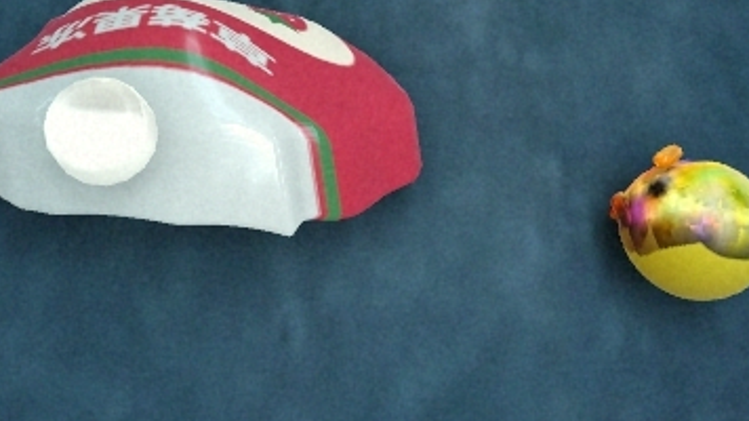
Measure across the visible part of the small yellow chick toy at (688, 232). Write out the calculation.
Real size ≈ 3.3 cm
Edge pixels: (645, 275), (746, 178)
Size in pixels = sqrt((746 - 645)^2 + (275 - 178)^2) = 140 px
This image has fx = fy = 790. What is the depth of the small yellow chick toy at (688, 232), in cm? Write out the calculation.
Distance from the camera = focal length * real size / size in pixels = 790 * 3.3 / 140 = 18.6 cm
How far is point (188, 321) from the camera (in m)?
0.189
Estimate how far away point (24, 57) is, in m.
0.164
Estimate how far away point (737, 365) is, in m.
0.204
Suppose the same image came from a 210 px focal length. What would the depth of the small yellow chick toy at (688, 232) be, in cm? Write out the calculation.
Distance from the camera = focal length * real size / size in pixels = 210 * 3.3 / 140 = 5.0 cm
